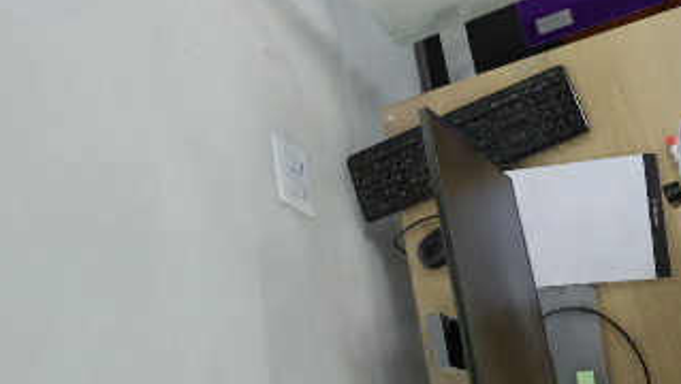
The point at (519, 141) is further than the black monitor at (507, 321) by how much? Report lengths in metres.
0.42 m.

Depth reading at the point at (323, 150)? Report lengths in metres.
I'd estimate 1.55 m.

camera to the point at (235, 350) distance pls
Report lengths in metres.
1.08 m.

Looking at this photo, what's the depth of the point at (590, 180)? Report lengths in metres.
It's 1.43 m away.

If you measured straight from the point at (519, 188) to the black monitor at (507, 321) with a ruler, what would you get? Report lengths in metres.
Around 0.45 m, point to point.

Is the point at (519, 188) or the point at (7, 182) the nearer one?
Closer: the point at (7, 182)

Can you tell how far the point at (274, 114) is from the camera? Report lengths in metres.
Roughly 1.39 m.

